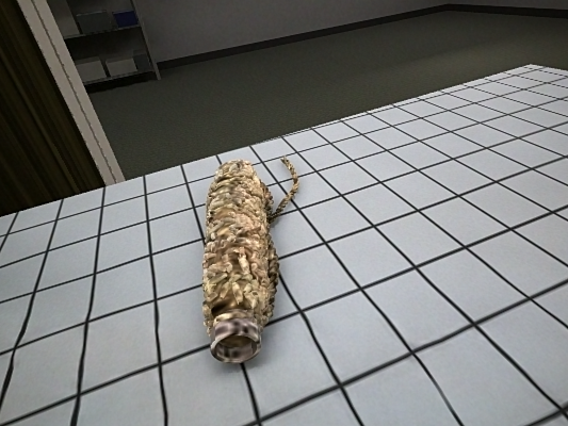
Operator: depth check: the spot at pixel (52, 235) vs the spot at pixel (326, 252), which is farther
Robot: the spot at pixel (52, 235)
Operator: For this image, determine the depth of the spot at pixel (553, 282).
Robot: approx. 19.2 centimetres
Operator: how far away is the spot at pixel (391, 412) from the camera in this shot
Robot: approx. 14.9 centimetres
Operator: Could you work out the distance between the spot at pixel (553, 282) and the spot at pixel (100, 350)?
Robot: approx. 24.9 centimetres
Operator: How much distance separates the camera from the spot at pixel (109, 396)?
Robot: approx. 17.3 centimetres
Operator: please estimate depth for the spot at pixel (100, 350)
Robot: approx. 19.5 centimetres
Operator: What's the distance from my viewpoint to the spot at pixel (106, 265)?
Robot: approx. 25.4 centimetres
Operator: Between the spot at pixel (106, 265) and the spot at pixel (52, 235), what's the distance?
Robot: approx. 7.6 centimetres
